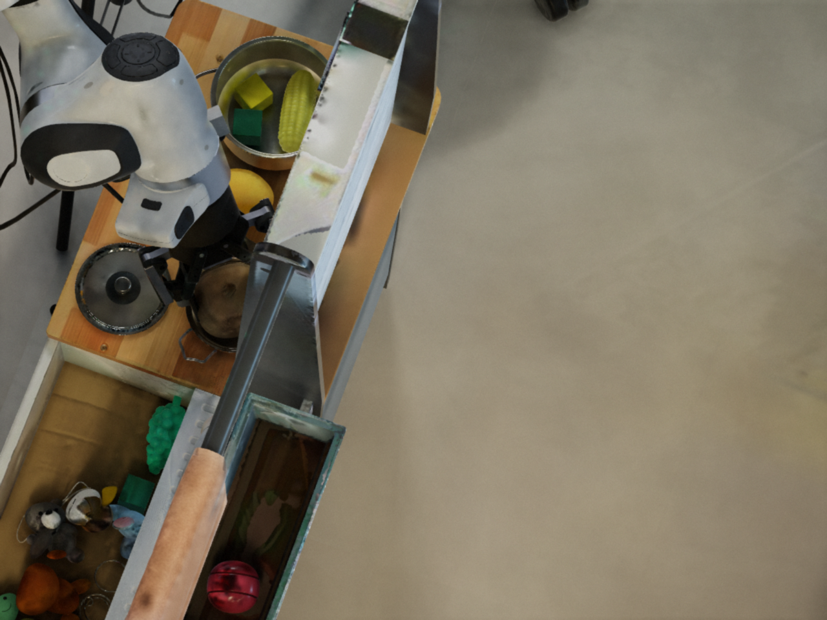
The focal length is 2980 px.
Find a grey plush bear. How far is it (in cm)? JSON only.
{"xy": [46, 514], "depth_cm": 303.7}
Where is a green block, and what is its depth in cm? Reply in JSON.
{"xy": [252, 121], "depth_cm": 308.6}
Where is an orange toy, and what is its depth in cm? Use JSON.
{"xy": [35, 597], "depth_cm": 300.0}
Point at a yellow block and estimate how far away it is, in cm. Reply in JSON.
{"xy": [251, 99], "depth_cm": 309.3}
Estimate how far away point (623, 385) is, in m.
3.661
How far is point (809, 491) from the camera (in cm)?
363.6
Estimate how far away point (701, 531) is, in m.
3.614
